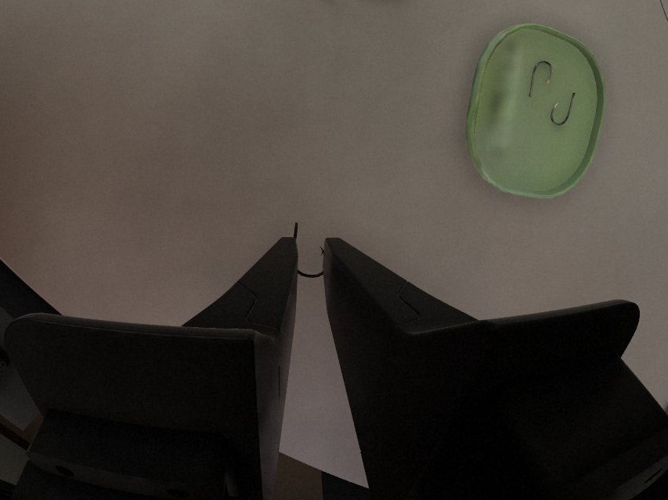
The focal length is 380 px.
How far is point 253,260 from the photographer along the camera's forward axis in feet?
0.471

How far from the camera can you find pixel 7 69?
92 mm

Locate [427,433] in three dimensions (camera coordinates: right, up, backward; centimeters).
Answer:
(1.4, -2.6, -4.7)

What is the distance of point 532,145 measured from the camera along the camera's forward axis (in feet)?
0.427

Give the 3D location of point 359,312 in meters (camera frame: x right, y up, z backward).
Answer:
(0.005, -0.012, -0.074)

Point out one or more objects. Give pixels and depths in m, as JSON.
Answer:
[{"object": "green shallow dish", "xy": [526, 153], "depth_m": 0.132}]

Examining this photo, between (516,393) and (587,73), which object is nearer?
(516,393)

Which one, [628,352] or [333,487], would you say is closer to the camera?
[628,352]

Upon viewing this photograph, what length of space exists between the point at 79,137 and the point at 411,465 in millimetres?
142

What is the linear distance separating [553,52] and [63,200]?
7.95 inches

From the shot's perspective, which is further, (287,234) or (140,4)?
(287,234)

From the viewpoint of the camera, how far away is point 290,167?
0.417 ft

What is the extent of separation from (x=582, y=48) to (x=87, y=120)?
19.1cm

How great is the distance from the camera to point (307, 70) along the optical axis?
0.111 metres

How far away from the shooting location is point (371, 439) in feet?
0.226

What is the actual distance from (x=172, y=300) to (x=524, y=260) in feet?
0.520

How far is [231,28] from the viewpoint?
0.332ft

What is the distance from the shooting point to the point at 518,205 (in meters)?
0.145
